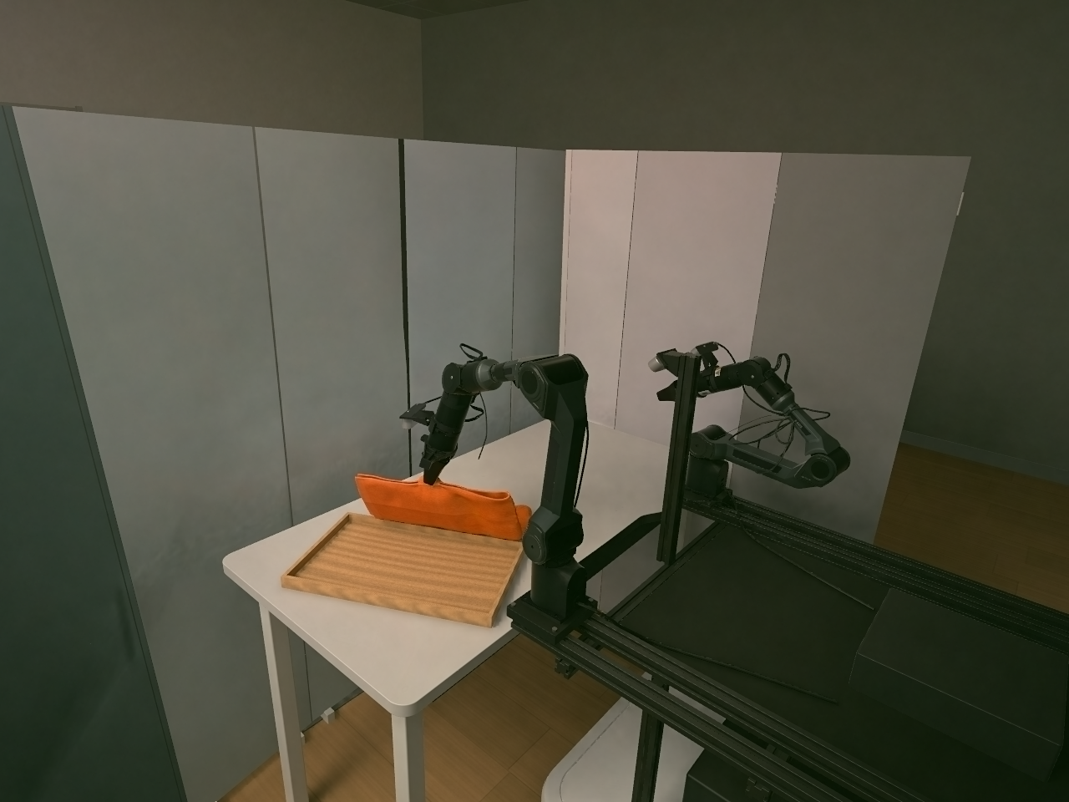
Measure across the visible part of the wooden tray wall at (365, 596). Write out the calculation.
Physical span ≈ 41.0 cm
Edges: (284, 581), (486, 620)
Span in the image = √((486 − 284)² + (620 − 581)²) = 206 px
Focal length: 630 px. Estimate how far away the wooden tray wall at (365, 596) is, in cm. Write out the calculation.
Distance from the camera = focal length × physical span ÷ span in the image = 630 × 41.0 ÷ 206 = 125.4 cm
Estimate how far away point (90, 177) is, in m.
1.06
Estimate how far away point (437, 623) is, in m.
1.16
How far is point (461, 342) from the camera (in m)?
1.91
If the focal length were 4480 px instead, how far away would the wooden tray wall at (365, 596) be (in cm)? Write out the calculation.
Distance from the camera = focal length × physical span ÷ span in the image = 4480 × 41.0 ÷ 206 = 891.7 cm
